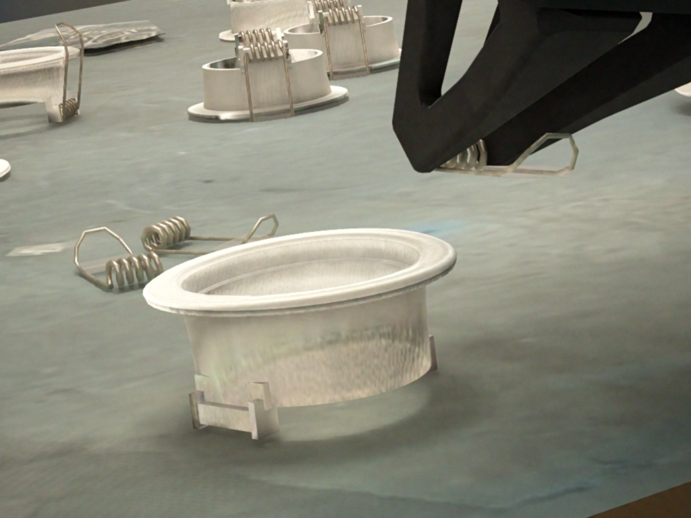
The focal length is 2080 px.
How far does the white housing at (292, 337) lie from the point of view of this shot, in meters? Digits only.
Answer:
0.379
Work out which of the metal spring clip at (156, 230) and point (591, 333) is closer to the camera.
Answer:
point (591, 333)
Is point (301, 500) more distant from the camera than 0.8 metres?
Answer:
no
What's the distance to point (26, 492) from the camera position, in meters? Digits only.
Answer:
0.375
